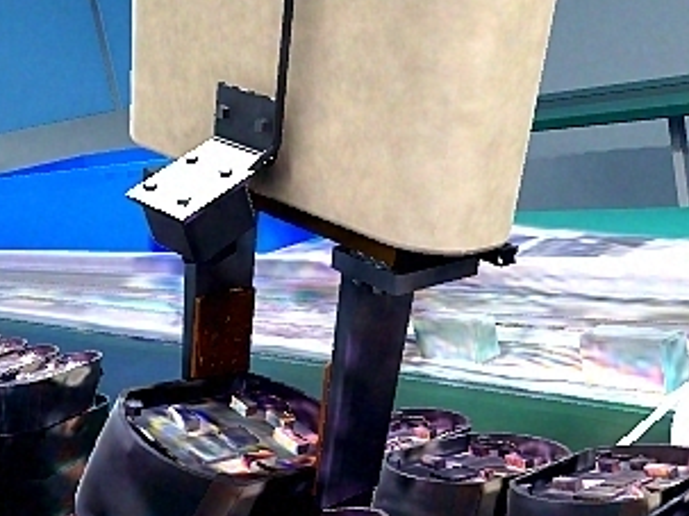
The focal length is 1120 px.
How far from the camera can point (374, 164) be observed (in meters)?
0.300

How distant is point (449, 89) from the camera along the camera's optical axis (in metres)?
0.284

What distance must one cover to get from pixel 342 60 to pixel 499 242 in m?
0.066

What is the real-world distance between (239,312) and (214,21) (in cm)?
10.8

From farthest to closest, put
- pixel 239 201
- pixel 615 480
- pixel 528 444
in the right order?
1. pixel 528 444
2. pixel 615 480
3. pixel 239 201

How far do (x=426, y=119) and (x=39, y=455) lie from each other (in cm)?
56.8

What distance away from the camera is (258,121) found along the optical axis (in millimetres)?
322

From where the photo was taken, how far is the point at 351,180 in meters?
0.307

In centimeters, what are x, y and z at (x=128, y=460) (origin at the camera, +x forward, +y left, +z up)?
(34.0, 6.6, -6.2)

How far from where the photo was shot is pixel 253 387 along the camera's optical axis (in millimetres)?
400

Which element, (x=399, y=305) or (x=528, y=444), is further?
(x=528, y=444)

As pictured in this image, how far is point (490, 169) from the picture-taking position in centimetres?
29.5

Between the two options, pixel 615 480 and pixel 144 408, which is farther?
pixel 615 480

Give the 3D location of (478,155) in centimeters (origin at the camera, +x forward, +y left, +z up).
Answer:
(29.1, -3.5, 2.7)

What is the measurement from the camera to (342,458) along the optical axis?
35.0 cm

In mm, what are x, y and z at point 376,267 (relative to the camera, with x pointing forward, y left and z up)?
(311, -9, -3)

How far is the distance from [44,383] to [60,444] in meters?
0.046

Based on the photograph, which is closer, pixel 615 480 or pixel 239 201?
pixel 239 201

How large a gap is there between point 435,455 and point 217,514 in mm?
189

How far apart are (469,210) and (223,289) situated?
0.405 feet

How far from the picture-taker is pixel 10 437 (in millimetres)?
784

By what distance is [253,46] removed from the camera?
0.326 meters

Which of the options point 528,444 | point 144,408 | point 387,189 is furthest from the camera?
point 528,444
